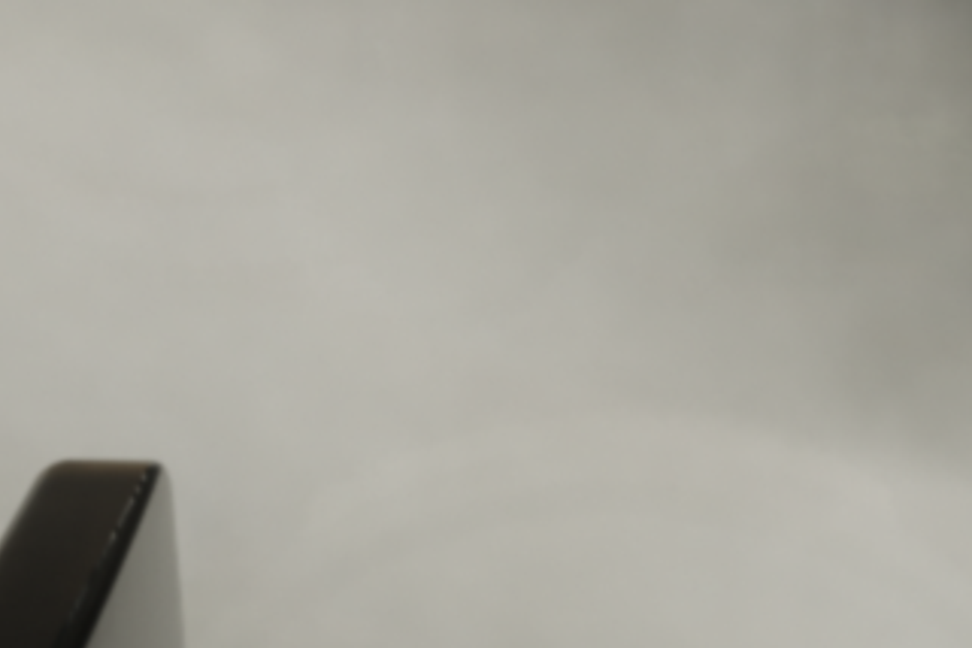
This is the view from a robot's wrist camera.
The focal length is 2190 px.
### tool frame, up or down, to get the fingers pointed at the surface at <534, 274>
down

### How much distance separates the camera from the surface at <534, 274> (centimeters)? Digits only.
23.5

